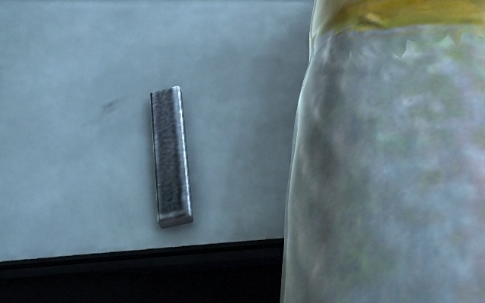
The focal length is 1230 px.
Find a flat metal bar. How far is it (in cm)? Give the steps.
Pixel: (170, 113)
Edge pixels: (153, 158), (187, 156)
Size in pixels = √((187 - 153)² + (158 - 156)²) = 34 px
Actual size ≈ 1.1 cm
Distance = focal length × actual size / size in pixels = 1230 × 1.1 / 34 = 39.8 cm
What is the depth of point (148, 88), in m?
0.418
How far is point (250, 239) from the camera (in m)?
0.363
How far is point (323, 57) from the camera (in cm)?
32.5
